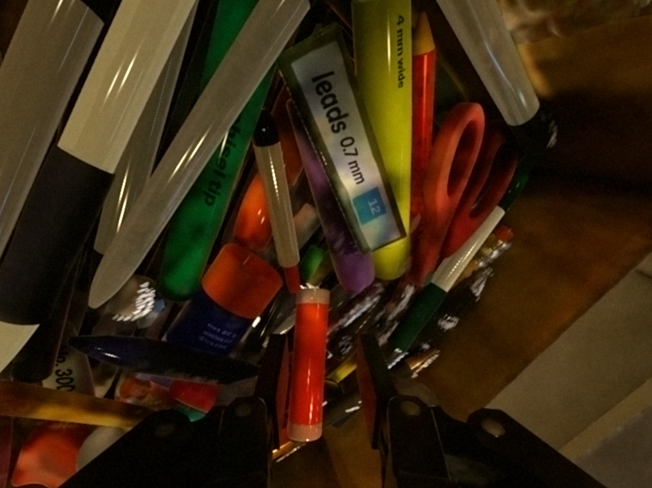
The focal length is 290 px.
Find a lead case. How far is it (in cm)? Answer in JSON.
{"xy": [317, 64], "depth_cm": 7.1}
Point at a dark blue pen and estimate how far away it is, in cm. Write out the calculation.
Pixel: (153, 361)
Edges: (161, 377), (164, 340)
Apparent span = sqrt((164 - 161)^2 + (377 - 340)^2) = 37 px
Physical span: about 1.1 cm
Distance = focal length * physical span / apparent span = 290 * 1.1 / 37 = 8.6 cm
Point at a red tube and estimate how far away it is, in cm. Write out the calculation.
Pixel: (312, 371)
Edges: (306, 393), (313, 287)
Apparent span = sqrt((313 - 306)^2 + (393 - 287)^2) = 106 px
Physical span: about 4.8 cm
Distance = focal length * physical span / apparent span = 290 * 4.8 / 106 = 13.1 cm
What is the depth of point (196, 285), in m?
0.108
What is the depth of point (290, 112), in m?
0.086
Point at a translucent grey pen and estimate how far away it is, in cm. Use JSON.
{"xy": [183, 164], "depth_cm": 6.9}
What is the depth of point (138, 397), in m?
0.095
